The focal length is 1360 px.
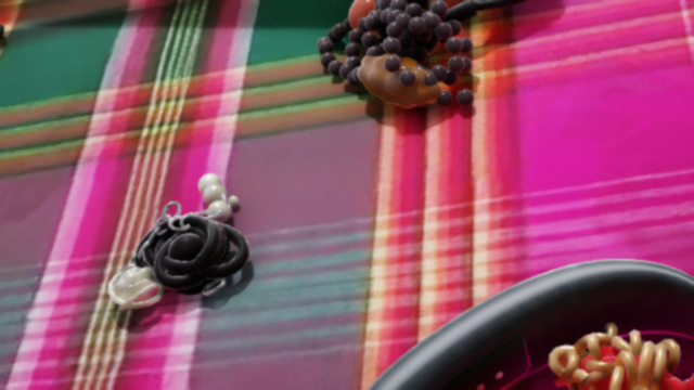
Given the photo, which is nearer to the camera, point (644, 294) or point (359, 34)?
point (644, 294)

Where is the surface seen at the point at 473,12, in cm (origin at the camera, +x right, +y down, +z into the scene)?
(3.0, -4.3, 32.3)

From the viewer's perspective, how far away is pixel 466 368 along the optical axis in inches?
9.30

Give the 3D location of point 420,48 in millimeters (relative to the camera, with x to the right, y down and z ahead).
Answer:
(17, -35, 320)

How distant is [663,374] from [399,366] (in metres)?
0.045

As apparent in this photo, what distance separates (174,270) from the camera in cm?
28.8

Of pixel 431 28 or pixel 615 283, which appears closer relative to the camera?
pixel 615 283

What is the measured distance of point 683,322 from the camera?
239 mm

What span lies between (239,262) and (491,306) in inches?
2.67

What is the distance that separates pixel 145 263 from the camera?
0.969 feet

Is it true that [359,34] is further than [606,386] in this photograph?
Yes

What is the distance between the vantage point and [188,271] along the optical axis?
0.940 feet

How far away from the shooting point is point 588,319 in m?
0.242

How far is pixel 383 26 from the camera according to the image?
0.327 m

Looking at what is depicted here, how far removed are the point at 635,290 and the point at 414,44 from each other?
0.105 metres

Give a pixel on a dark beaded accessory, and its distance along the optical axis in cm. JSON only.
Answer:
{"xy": [414, 33], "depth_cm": 31.4}

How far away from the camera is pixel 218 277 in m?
0.287

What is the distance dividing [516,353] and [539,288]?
12 millimetres
